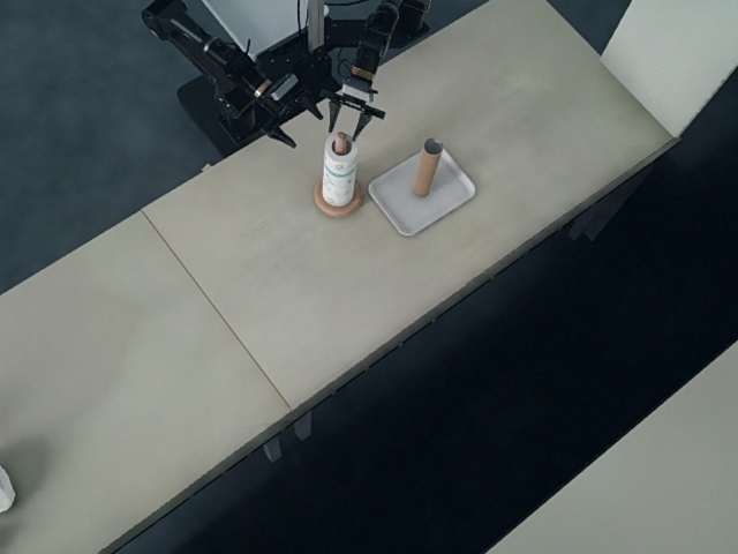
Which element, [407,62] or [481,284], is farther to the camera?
[407,62]

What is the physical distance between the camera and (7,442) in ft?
6.210

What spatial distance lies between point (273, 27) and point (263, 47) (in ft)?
0.271

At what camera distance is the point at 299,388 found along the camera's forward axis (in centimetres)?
198.9

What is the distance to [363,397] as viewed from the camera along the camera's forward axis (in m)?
2.753

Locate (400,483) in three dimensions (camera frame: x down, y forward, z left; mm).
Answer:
(693, 2657, -107)

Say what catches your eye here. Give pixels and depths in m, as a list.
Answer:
- white tray (396, 199): 2.198 m
- wooden paper towel holder (322, 202): 2.156 m
- empty brown cardboard tube (431, 157): 1.986 m
- white paper towel roll (338, 179): 2.009 m

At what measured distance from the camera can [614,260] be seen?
3.013 m

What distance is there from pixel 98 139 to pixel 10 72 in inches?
18.63

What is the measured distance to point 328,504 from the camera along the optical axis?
8.579 feet

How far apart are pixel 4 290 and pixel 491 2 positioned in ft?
6.354

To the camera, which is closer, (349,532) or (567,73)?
(567,73)

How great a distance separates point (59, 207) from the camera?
293.0 centimetres

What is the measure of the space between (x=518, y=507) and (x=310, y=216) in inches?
49.26

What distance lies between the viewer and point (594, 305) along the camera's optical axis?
9.647 feet

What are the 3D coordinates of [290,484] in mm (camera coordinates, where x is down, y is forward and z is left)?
(690, 2630, 263)

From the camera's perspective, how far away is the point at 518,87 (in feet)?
7.760

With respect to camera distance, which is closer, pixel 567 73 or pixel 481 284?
pixel 481 284
